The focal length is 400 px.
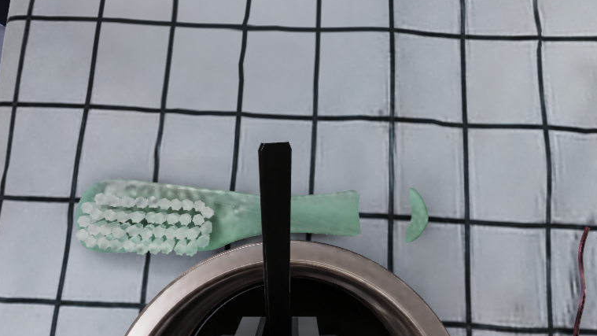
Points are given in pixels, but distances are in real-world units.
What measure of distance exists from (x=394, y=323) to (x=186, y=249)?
91 millimetres

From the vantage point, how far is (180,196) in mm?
189

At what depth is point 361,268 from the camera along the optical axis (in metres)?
0.145

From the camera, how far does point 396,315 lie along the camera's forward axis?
149 mm

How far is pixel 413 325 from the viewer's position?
14.2 centimetres

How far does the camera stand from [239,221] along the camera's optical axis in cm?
18.7

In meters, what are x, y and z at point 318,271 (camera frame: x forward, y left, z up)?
(0.154, -0.008, -0.041)

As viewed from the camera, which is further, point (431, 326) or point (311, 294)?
point (311, 294)

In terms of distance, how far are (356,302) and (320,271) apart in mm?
35

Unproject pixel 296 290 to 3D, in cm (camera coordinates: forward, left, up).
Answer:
(17.6, 0.1, -5.5)

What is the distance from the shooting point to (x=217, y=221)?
187mm

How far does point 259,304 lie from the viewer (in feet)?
0.573

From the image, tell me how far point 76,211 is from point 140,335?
0.079 metres

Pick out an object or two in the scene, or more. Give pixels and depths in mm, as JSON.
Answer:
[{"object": "dark spoon", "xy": [279, 156], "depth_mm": 97}, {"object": "green brush", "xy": [171, 225], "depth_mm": 185}]

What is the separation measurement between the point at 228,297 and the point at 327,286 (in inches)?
1.74

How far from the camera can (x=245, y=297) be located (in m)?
0.175

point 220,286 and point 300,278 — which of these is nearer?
point 220,286

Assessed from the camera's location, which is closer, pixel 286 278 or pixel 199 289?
pixel 286 278
